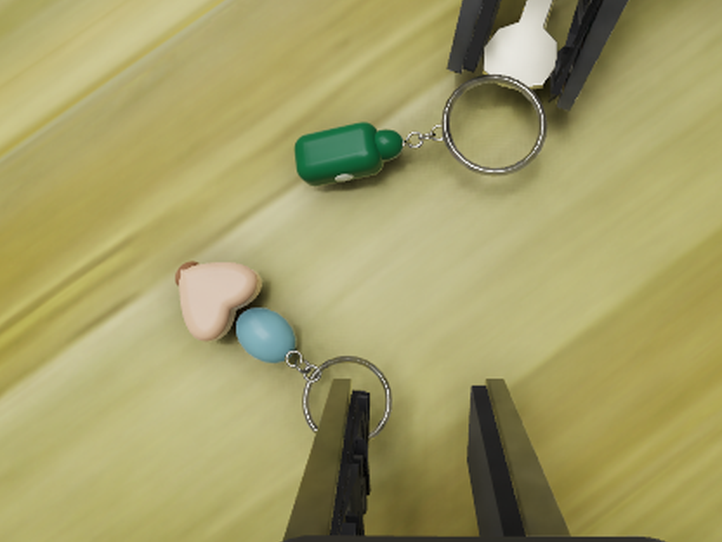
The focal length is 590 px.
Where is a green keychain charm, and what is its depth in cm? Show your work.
Pixel: (325, 146)
Edges: (295, 163), (435, 135)
Span in the image = √((435 - 295)² + (163 - 135)²) = 143 px
Real span ≈ 3.7 cm
Distance = focal length · real span / span in the image = 590 · 3.7 / 143 = 15.3 cm
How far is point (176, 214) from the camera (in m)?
0.163
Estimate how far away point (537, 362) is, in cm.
15.9
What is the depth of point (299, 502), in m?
0.087
